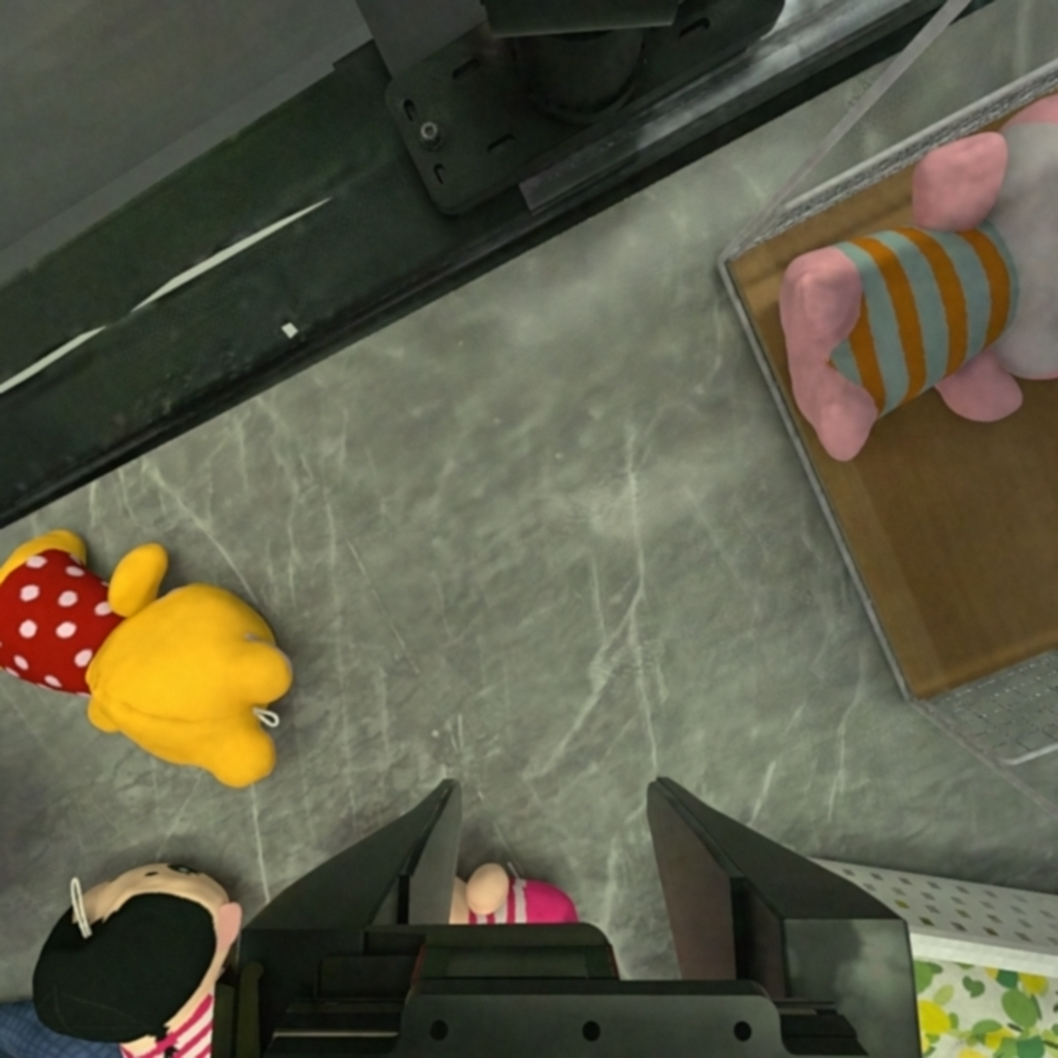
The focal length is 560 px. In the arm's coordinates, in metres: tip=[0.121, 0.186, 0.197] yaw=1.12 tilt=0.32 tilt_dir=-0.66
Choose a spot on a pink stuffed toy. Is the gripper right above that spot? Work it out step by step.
Pink stuffed toy: pixel (864, 327)
Where the gripper would land: (563, 612)
Error right in the image ~ 0.135 m
Error up in the image ~ 0.166 m
Image right, in the arm's axes = (cos(yaw), sin(yaw)) = (cos(1.12), sin(1.12)) = (0.436, 0.900)
Image up, in the arm's axes = (-sin(yaw), cos(yaw)) = (-0.900, 0.436)
Move = error right * image right + error up * image up = 0.135 * (0.436, 0.900) + 0.166 * (-0.900, 0.436) = (-0.091, 0.194) m
Target = tip + move = (0.121, 0.186) + (-0.091, 0.194) = (0.030, 0.380) m
Length of the move = sqrt((-0.091)**2 + 0.194**2) = 0.214 m
Lined up (within 0.02 m)? 0.214 >= 0.02, so no
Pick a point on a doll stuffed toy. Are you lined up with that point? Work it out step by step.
Doll stuffed toy: pixel (149, 944)
Where the gripper would land: (563, 612)
Error right in the image ~ -0.253 m
Error up in the image ~ -0.194 m
Image right, in the arm's axes = (cos(yaw), sin(yaw)) = (cos(1.12), sin(1.12)) = (0.436, 0.900)
Image up, in the arm's axes = (-sin(yaw), cos(yaw)) = (-0.900, 0.436)
Move = error right * image right + error up * image up = -0.253 * (0.436, 0.900) + (-0.194) * (-0.900, 0.436) = (0.064, -0.312) m
Target = tip + move = (0.121, 0.186) + (0.064, -0.312) = (0.185, -0.126) m
Length of the move = sqrt(0.064**2 + (-0.312)**2) = 0.318 m
Lined up (within 0.02 m)? 0.318 >= 0.02, so no
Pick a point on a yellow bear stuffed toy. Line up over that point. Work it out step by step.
Yellow bear stuffed toy: pixel (123, 655)
Where the gripper would land: (563, 612)
Error right in the image ~ -0.245 m
Error up in the image ~ -0.005 m
Image right, in the arm's axes = (cos(yaw), sin(yaw)) = (cos(1.12), sin(1.12)) = (0.436, 0.900)
Image up, in the arm's axes = (-sin(yaw), cos(yaw)) = (-0.900, 0.436)
Move = error right * image right + error up * image up = -0.245 * (0.436, 0.900) + (-0.005) * (-0.900, 0.436) = (-0.102, -0.223) m
Target = tip + move = (0.121, 0.186) + (-0.102, -0.223) = (0.019, -0.037) m
Length of the move = sqrt((-0.102)**2 + (-0.223)**2) = 0.245 m
Lined up before the move (within 0.02 m)? 0.245 >= 0.02, so no
